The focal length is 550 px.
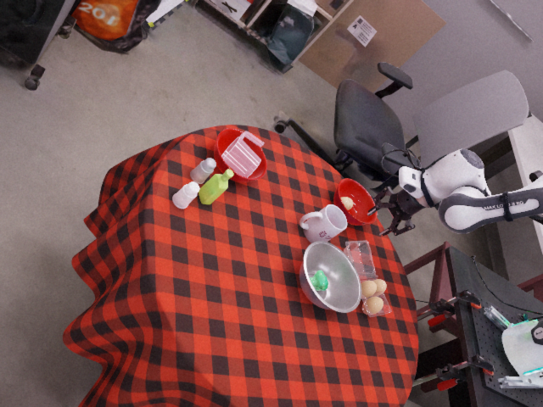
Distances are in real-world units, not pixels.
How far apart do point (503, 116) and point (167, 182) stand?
1763 millimetres

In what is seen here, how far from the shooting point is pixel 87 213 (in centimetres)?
202.3

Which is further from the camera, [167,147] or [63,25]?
[63,25]

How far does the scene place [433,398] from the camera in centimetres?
270.1

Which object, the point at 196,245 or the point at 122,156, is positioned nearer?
the point at 196,245

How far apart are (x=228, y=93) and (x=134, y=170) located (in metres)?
1.41

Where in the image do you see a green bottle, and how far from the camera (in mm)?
[217,186], 1311 mm

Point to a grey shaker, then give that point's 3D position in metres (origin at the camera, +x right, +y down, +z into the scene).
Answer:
[196,175], at (-0.187, -0.071, 1.371)

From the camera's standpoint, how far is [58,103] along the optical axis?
2.20 m

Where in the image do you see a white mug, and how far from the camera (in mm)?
(313, 228), 1520 mm

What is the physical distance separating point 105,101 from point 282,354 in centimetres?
153.1

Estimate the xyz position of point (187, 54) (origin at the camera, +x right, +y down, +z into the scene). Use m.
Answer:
(-0.443, -0.782, 2.885)

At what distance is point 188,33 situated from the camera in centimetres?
299.1

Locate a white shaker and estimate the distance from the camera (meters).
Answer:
[178,200], 1.294 meters

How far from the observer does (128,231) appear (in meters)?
1.26

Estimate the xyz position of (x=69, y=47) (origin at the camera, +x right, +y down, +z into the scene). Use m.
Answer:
(-0.877, -0.677, 2.391)

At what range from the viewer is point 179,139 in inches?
59.56

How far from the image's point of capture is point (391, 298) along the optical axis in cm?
164.6

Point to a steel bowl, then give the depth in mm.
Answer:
(347,292), 1468 mm

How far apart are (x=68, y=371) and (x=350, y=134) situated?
1.54 meters

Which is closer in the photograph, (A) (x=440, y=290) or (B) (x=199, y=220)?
(B) (x=199, y=220)

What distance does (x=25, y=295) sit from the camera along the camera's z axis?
5.679 feet
